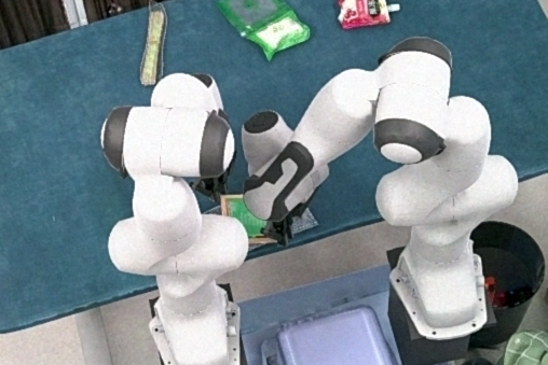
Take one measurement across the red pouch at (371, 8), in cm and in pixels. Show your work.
Real span ≈ 11.1 cm
Opposite edges: (341, 11), (390, 7)
Span in the image = √((390 − 341)² + (11 − 7)²) = 49 px
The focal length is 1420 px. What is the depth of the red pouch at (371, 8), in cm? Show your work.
Distance from the camera = focal length × real span / span in the image = 1420 × 11.1 / 49 = 321.7 cm
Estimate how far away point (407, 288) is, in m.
2.874
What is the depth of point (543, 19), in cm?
317.3
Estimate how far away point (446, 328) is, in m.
2.821
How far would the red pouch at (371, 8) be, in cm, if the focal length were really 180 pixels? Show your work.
Distance from the camera = focal length × real span / span in the image = 180 × 11.1 / 49 = 40.8 cm
